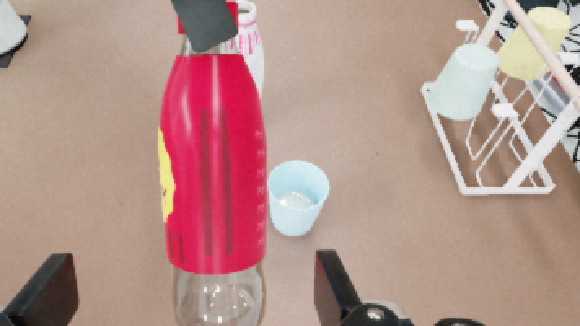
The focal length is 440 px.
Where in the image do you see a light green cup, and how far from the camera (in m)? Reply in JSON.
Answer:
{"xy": [470, 95], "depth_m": 0.632}

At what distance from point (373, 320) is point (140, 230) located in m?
0.522

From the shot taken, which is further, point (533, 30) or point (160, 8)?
point (160, 8)

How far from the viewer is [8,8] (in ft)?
2.516

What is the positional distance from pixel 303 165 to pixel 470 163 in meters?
0.291

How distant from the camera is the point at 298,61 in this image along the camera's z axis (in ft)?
2.748

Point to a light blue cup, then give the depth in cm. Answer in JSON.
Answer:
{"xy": [295, 189], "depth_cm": 60.8}

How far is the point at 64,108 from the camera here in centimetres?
70.7

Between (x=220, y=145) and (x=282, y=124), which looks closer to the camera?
(x=220, y=145)

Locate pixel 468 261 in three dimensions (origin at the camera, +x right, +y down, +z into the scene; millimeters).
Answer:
(230, 131, 599)

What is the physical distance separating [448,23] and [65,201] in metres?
0.812

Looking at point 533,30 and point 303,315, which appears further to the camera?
point 533,30

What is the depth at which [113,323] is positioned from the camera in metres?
0.493

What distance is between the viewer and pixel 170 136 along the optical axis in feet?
0.670

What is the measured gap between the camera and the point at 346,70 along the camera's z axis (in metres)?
0.830

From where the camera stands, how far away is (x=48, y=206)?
58.5 centimetres

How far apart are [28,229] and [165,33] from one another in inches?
18.67

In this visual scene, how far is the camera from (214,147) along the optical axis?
20.0cm

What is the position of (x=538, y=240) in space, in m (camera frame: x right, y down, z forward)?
(0.333, 0.107, 0.632)
